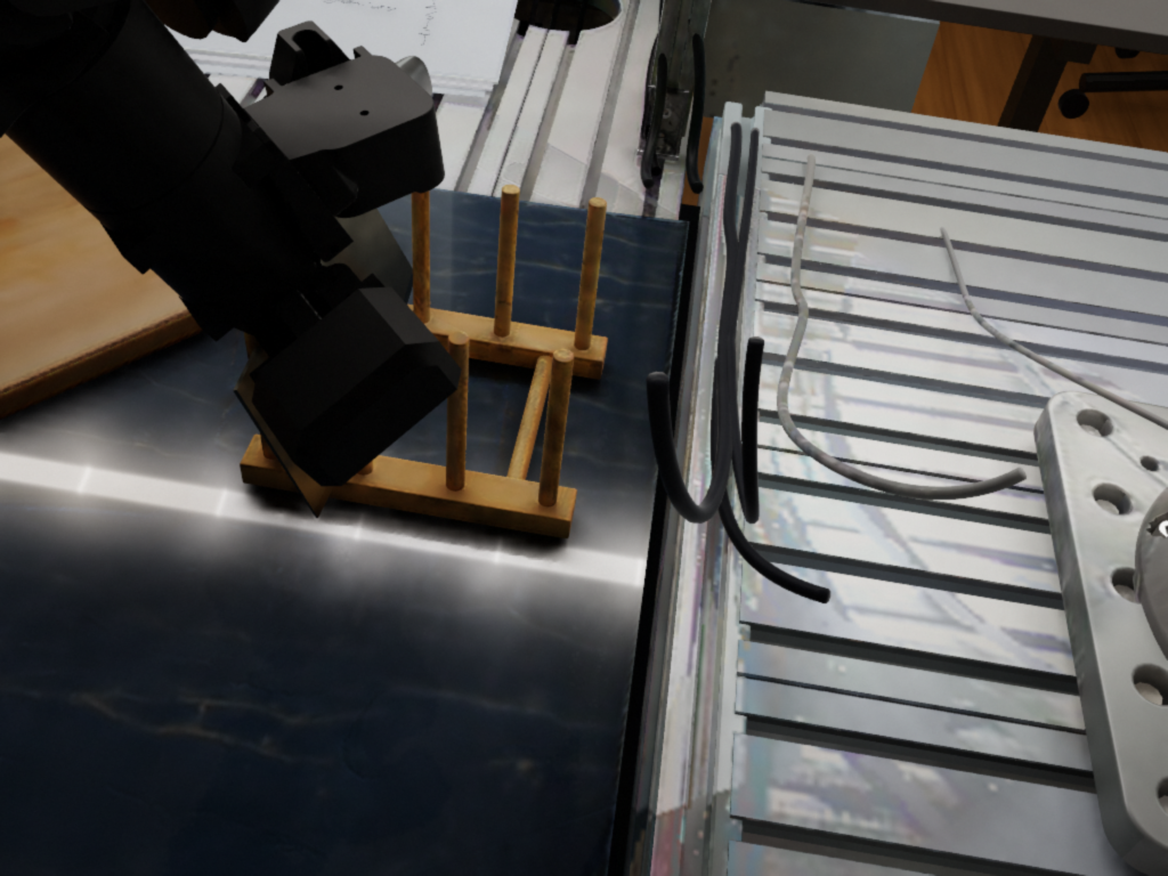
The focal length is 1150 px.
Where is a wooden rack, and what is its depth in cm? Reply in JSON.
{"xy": [527, 340], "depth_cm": 60.9}
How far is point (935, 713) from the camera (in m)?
0.42
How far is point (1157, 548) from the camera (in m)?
0.44
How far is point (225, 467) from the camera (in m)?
0.55
